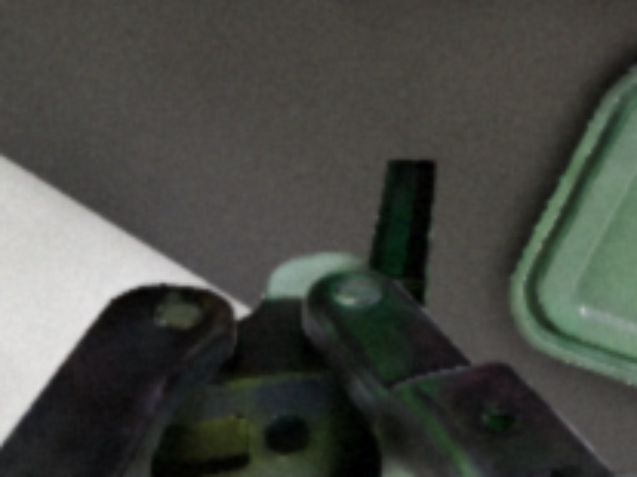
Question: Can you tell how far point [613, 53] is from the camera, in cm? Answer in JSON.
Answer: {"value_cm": 25.6}

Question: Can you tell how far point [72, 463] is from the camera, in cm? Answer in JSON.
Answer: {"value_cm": 9.5}

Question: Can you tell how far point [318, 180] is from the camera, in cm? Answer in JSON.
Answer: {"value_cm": 28.0}

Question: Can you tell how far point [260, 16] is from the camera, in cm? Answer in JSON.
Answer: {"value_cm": 26.1}

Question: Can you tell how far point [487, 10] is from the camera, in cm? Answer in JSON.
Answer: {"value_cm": 25.4}

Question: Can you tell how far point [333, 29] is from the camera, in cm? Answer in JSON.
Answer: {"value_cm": 26.1}

